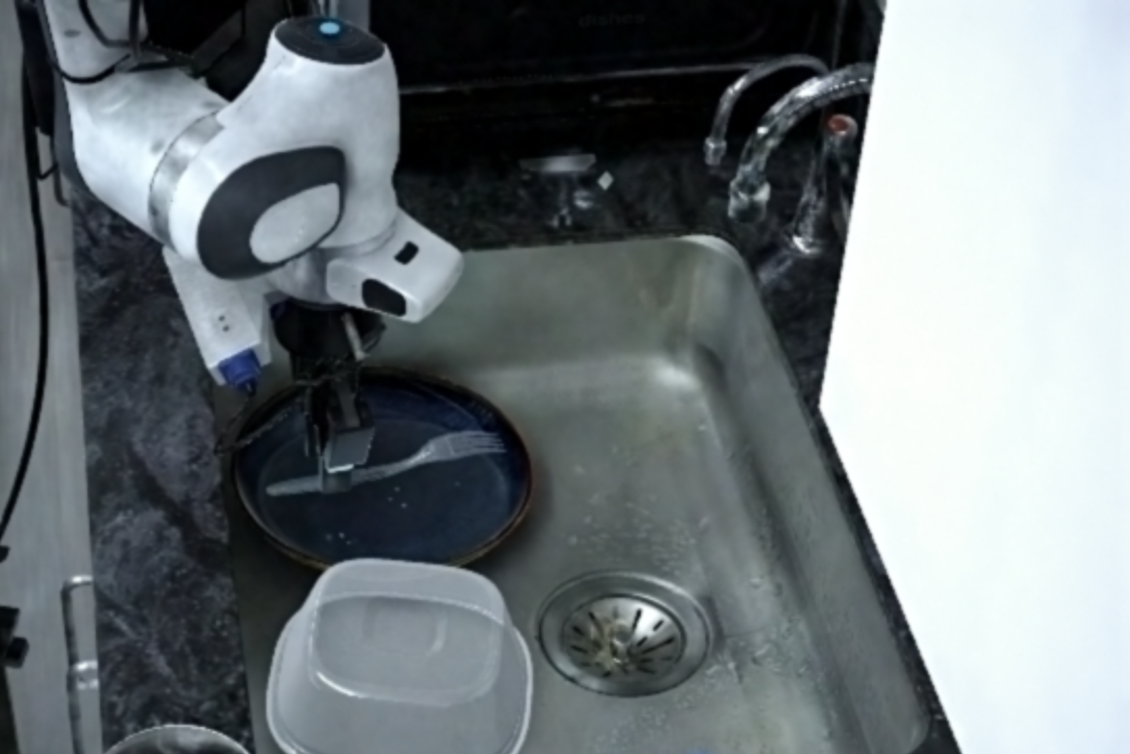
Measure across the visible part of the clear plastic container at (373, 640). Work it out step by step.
Physical size ≈ 17.5 cm
Opposite edges: (273, 660), (532, 686)
Size in pixels = √((532 - 273)² + (686 - 660)²) = 260 px
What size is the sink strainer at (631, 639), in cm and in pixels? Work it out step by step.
Physical size ≈ 8.4 cm
Opposite edges: (562, 639), (682, 639)
Size in pixels = 682 - 562 = 120 px
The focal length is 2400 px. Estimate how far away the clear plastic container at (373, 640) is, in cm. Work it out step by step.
Depth = focal length · physical size / size in pixels = 2400 · 17.5 / 260 = 161.5 cm
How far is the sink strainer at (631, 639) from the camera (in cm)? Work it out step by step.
Depth = focal length · physical size / size in pixels = 2400 · 8.4 / 120 = 168.0 cm
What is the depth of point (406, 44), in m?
1.74
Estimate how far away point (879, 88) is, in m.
0.80
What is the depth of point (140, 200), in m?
1.47
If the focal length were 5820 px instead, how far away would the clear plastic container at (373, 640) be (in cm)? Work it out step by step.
Depth = focal length · physical size / size in pixels = 5820 · 17.5 / 260 = 391.7 cm
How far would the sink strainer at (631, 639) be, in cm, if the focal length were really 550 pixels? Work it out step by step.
Depth = focal length · physical size / size in pixels = 550 · 8.4 / 120 = 38.5 cm
